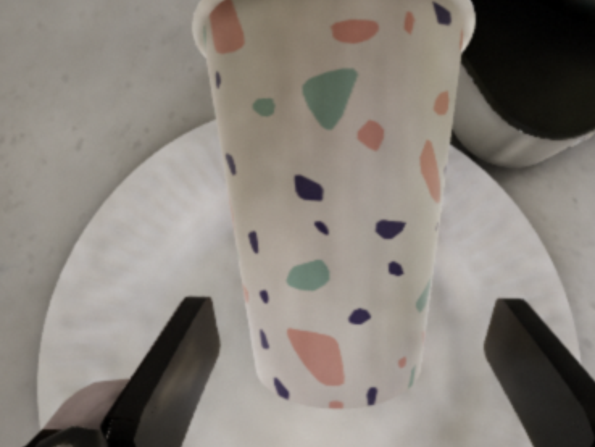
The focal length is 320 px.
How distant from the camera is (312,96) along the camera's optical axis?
0.241 ft

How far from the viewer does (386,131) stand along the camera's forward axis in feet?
0.244

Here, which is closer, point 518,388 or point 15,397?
point 518,388

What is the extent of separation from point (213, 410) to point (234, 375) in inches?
0.68

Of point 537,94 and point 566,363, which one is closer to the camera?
point 566,363

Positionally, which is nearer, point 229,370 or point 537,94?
point 537,94

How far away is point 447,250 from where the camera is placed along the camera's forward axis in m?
0.142

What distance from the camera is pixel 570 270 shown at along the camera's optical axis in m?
0.142

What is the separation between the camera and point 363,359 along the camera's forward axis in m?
0.085

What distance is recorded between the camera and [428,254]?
89mm

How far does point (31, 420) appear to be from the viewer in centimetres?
15.7

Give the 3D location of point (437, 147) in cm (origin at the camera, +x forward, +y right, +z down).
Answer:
(8.3, 3.9, -2.1)

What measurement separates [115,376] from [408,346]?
0.130 meters

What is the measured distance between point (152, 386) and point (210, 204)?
10.2 cm

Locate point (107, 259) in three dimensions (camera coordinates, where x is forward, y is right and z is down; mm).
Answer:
(154, -83, 16)

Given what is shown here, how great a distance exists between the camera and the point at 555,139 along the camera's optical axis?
0.118 m
